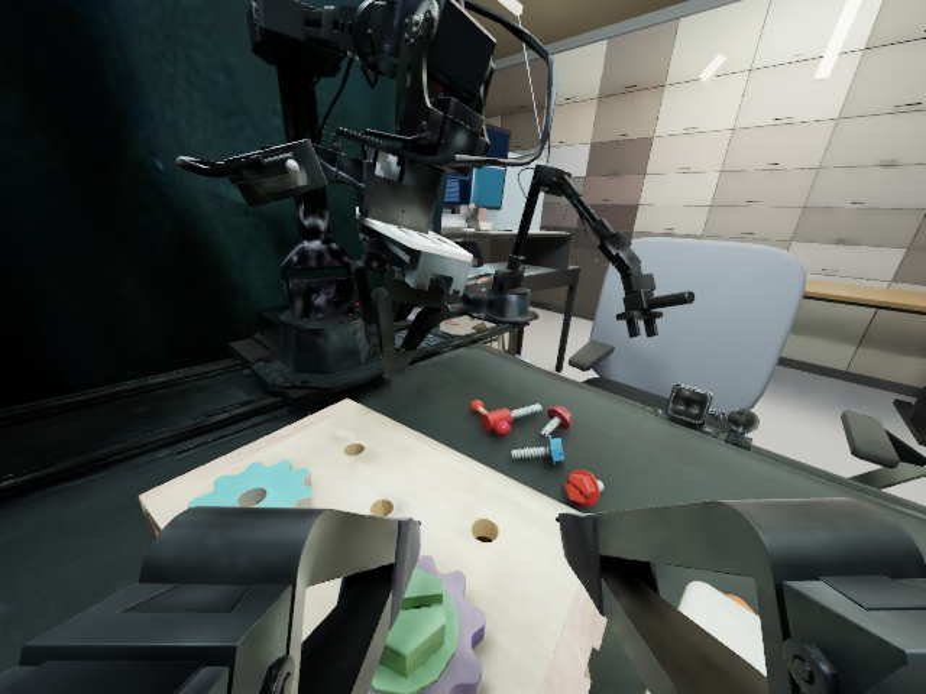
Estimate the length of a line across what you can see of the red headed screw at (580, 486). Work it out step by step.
Real span ~ 3.4 cm
Endpoints: (567, 480), (598, 495)
Apparent span = sqrt((598 - 567)**2 + (495 - 480)**2) = 34 px
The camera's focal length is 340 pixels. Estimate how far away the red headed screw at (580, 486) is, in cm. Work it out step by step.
Depth = focal length * real span / apparent span = 340 * 3.4 / 34 = 34.0 cm
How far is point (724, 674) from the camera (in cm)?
6.2
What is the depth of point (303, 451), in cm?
20.5
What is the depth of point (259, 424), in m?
0.44
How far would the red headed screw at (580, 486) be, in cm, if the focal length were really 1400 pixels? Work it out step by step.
Depth = focal length * real span / apparent span = 1400 * 3.4 / 34 = 140.0 cm
